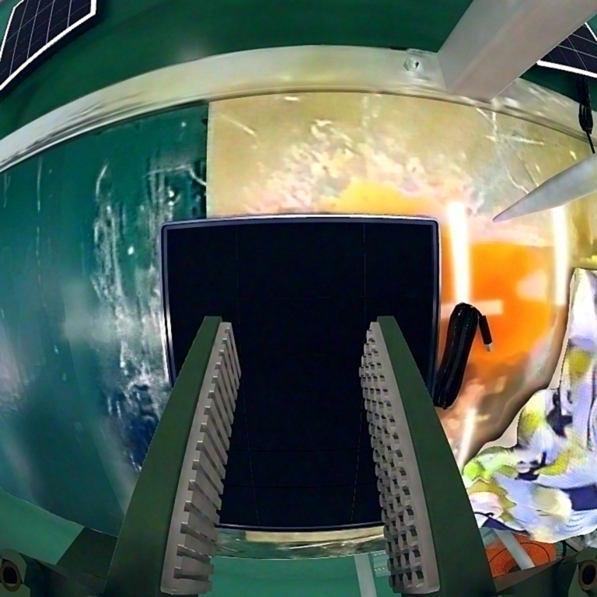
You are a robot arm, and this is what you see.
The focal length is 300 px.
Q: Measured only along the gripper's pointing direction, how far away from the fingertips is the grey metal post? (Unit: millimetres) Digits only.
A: 104
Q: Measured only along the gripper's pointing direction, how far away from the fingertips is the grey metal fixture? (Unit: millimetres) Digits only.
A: 16
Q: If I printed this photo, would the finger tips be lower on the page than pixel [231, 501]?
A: no
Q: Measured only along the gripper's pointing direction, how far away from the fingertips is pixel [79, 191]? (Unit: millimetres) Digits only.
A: 112
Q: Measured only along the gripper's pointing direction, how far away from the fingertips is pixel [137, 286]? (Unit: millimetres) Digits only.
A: 78
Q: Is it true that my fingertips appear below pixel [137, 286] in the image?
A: yes
